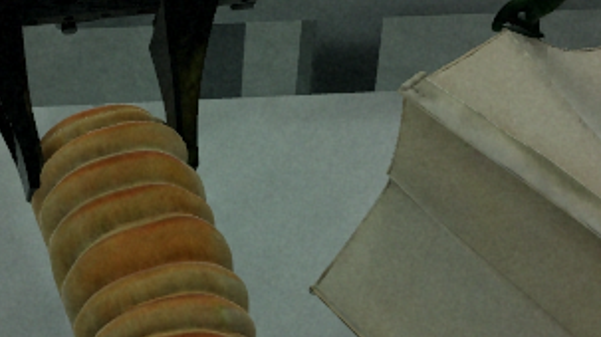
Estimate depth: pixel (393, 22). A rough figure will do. That's 2.50 m.
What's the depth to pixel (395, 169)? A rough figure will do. The camera is 0.76 m from pixel (395, 169).
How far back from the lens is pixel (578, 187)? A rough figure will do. That's 0.69 m.
